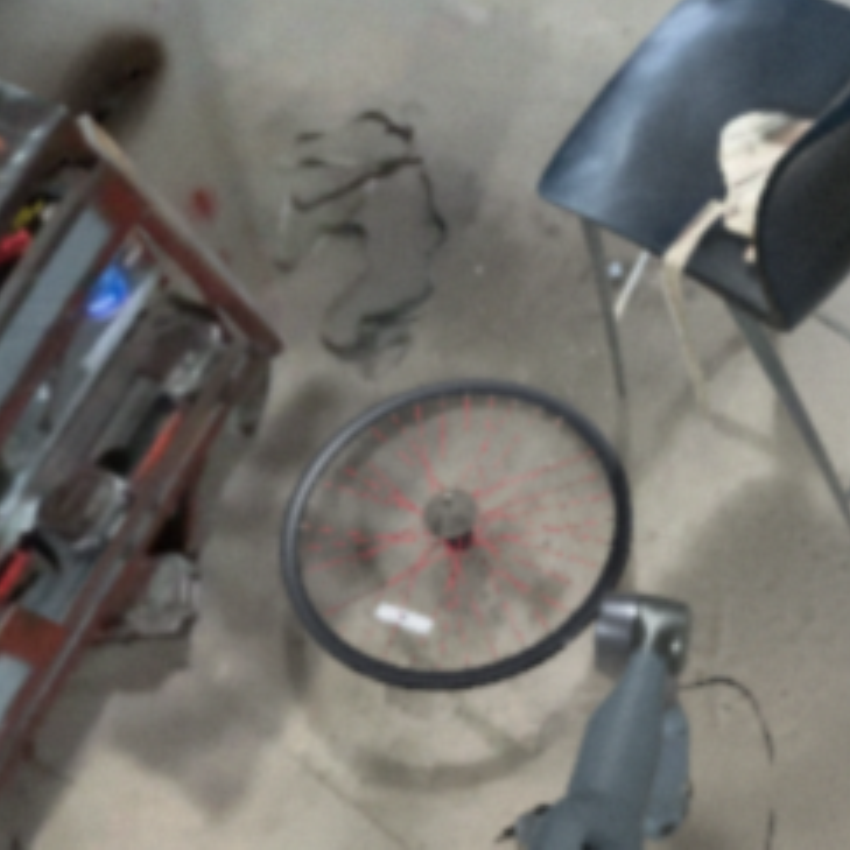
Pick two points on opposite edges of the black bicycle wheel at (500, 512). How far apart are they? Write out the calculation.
Real span: about 59.5 cm
Endpoints: (297, 614), (616, 455)
Apparent span = sqrt((616 - 297)^2 + (614 - 455)^2) = 356 px
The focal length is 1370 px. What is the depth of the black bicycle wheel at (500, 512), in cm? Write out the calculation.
Depth = focal length * real span / apparent span = 1370 * 59.5 / 356 = 229.0 cm
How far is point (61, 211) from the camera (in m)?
1.868
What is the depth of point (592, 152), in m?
1.787
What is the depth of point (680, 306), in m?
1.741
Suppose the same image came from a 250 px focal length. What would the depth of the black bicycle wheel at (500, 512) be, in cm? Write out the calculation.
Depth = focal length * real span / apparent span = 250 * 59.5 / 356 = 41.8 cm
